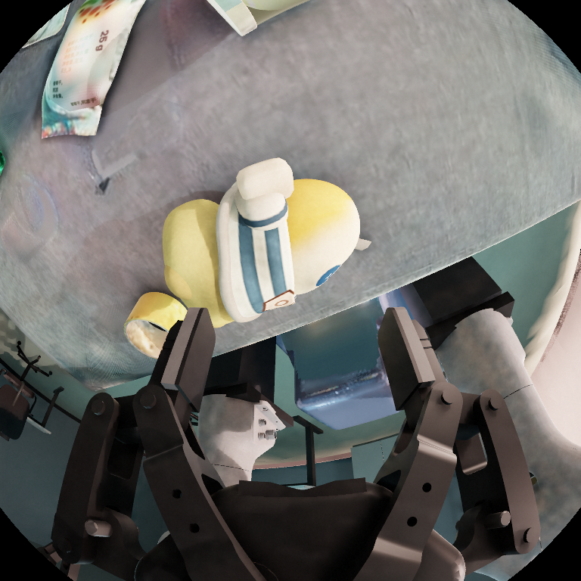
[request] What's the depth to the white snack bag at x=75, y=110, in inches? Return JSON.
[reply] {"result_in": 5.3}
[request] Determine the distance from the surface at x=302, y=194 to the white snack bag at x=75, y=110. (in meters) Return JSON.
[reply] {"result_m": 0.254}
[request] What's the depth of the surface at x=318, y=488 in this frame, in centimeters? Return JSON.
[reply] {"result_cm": 4.6}
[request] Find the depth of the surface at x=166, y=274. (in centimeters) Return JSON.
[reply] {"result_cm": 15.0}
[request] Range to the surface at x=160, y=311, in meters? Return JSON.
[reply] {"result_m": 0.282}
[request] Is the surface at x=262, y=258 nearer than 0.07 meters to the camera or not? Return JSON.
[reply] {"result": false}
